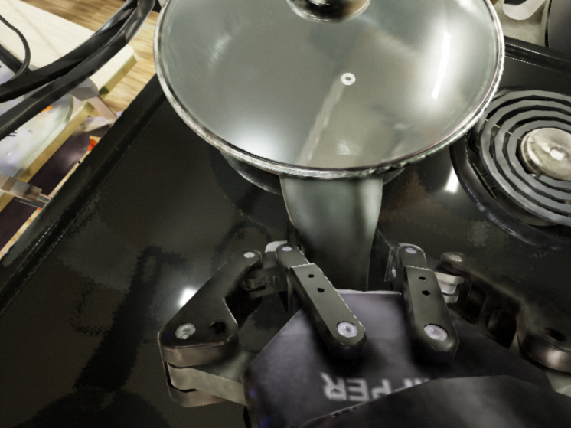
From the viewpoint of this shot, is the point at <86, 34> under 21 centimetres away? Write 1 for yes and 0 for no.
0
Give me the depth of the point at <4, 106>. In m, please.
0.378 metres
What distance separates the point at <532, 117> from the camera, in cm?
24.9 centimetres
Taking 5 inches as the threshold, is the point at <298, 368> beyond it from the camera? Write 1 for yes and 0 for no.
0
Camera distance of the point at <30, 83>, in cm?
9.0 centimetres
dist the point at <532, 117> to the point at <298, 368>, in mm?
331 millimetres
